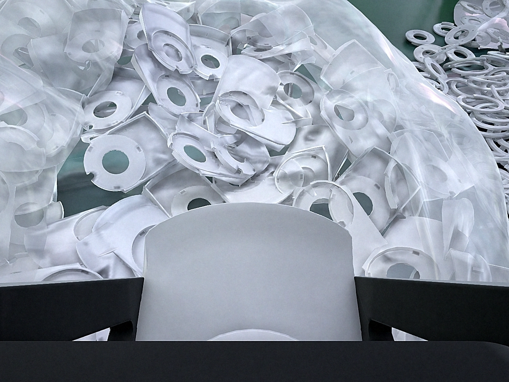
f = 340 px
Point the gripper at the loose housing located at <170, 33>: going by the camera picture, up or down?

up

Along the approach direction, how far is the loose housing located at <170, 33> past the fingertips, in mm? Digits only.

304

The loose housing located at <170, 33> on the left side of the tool? (yes/no)

Yes.

